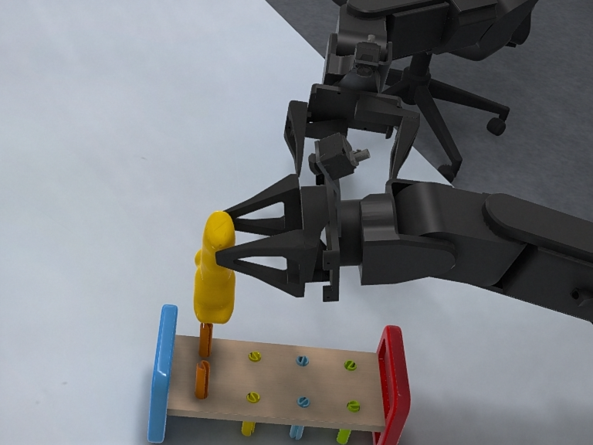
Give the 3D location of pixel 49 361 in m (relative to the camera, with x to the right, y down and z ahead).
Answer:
(-0.249, 0.140, 0.896)

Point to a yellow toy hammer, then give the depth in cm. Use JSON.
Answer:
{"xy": [208, 295], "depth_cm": 79.5}

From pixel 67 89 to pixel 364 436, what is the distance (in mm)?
676

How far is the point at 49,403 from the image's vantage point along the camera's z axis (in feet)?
2.817

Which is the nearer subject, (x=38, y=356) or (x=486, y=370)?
(x=38, y=356)

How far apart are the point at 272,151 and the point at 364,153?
1.797 ft

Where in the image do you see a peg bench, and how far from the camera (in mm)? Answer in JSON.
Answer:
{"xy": [289, 378], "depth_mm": 859}

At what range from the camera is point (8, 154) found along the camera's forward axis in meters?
1.134

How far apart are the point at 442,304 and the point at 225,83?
0.505m

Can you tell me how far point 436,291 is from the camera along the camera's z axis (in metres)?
1.063

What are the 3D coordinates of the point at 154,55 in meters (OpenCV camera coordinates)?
(-0.217, -0.257, 1.368)

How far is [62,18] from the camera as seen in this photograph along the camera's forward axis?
1.410m

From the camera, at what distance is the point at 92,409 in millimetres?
861

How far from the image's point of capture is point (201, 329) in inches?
33.07

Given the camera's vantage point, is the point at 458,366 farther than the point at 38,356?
Yes

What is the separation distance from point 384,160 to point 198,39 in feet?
1.275

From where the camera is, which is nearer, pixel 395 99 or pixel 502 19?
pixel 395 99

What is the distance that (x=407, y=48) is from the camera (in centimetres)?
114.0

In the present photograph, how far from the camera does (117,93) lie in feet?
4.184
